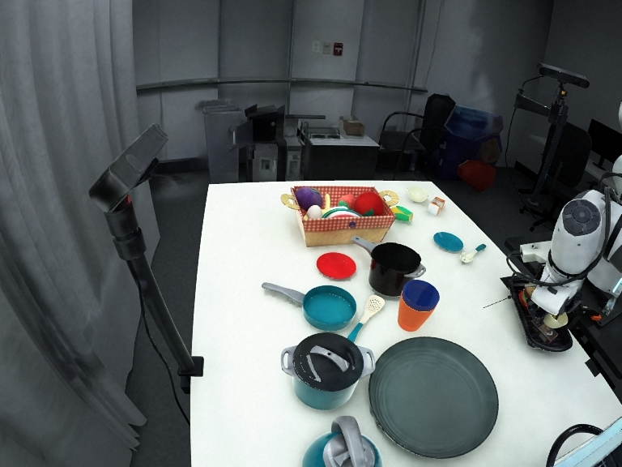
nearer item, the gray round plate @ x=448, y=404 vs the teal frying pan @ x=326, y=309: The gray round plate.
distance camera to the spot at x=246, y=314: 64.8 cm.
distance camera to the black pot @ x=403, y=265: 77.1 cm.
